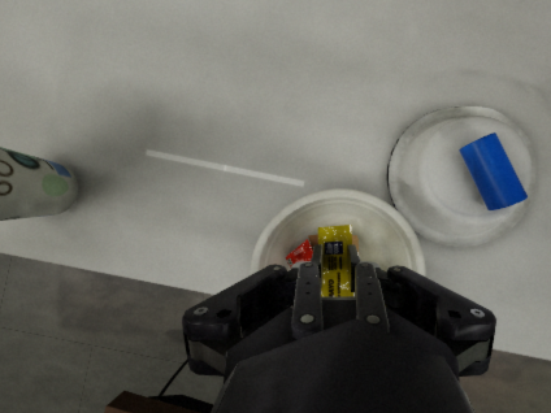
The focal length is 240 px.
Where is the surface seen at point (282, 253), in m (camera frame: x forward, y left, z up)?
(0.252, -0.013, -0.049)

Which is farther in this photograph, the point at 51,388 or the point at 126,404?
the point at 51,388

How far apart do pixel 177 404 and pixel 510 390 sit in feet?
4.48

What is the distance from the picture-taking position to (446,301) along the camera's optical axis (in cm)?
9.4

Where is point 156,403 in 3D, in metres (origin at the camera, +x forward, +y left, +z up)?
(0.487, 0.191, -0.347)

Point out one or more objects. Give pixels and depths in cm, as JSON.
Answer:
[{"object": "blue cylinder", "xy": [498, 183], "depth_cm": 15.8}]

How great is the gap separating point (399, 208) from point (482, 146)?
0.313ft

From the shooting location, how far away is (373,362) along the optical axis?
0.159 feet

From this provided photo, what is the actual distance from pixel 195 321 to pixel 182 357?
1362 millimetres

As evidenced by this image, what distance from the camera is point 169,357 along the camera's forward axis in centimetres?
126.4

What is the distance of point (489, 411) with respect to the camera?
2.912 feet

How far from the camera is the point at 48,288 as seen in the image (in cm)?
141.5

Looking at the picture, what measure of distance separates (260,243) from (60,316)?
1573 mm

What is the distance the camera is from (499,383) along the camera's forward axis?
87.8 cm

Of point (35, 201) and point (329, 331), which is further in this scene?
point (35, 201)

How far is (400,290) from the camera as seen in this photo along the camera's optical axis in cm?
12.6

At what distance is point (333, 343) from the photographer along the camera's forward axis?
54 mm
